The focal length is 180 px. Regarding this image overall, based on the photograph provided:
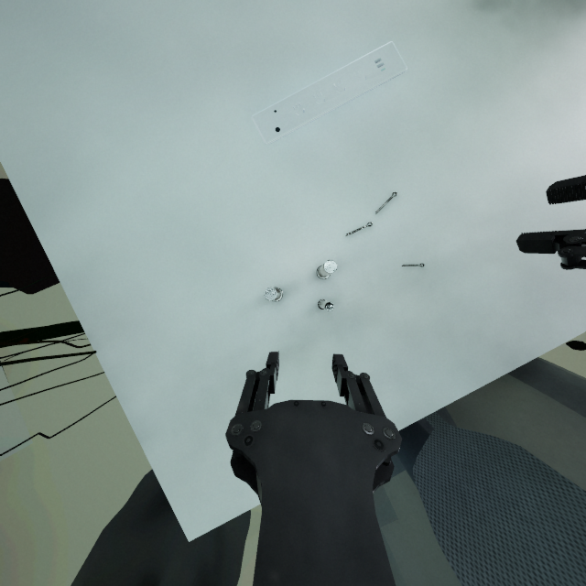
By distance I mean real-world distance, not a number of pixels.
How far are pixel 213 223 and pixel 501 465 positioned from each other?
23.44 inches

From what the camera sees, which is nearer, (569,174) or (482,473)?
(482,473)

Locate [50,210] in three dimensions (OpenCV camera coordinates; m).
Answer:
(-0.446, -0.153, 0.324)

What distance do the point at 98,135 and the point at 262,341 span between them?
0.485 m

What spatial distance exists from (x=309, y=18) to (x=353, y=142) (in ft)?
0.803

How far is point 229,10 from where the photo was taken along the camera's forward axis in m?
0.325

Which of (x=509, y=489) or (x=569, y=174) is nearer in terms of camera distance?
(x=509, y=489)

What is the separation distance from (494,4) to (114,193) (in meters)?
0.774

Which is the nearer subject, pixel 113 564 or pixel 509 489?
pixel 509 489

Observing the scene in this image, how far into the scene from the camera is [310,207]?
318 millimetres

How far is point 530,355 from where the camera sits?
310mm

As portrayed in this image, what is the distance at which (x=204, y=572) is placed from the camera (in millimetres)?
503

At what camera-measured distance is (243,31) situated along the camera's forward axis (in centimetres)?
32.5

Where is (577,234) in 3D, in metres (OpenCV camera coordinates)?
(0.200, -0.041, 0.124)

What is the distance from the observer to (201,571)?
500 millimetres

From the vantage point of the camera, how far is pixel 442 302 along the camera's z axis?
1.028 feet

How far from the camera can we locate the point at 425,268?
0.314m
